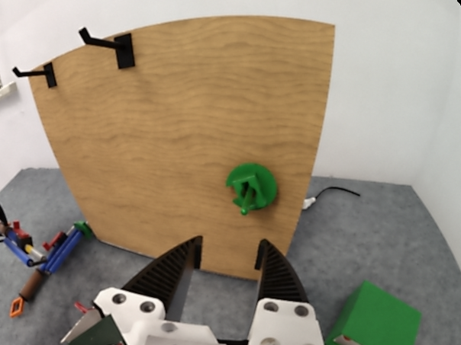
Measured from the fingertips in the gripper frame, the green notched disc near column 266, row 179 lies 0.02m to the right, 0.03m up and 0.04m forward.
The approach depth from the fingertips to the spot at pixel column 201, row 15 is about 0.23m.
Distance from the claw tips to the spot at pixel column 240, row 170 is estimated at 0.05m.
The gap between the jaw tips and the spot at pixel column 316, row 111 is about 0.09m.
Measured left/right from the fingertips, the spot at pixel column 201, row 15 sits 0.05m to the left.
